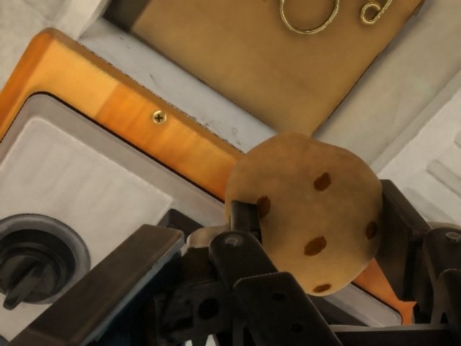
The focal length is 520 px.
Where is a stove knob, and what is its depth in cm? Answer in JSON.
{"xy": [49, 269], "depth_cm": 23.1}
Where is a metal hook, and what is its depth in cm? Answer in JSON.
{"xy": [336, 1], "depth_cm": 30.4}
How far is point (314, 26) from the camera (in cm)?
31.2
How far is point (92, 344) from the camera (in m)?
0.089
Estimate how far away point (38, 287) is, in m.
0.233
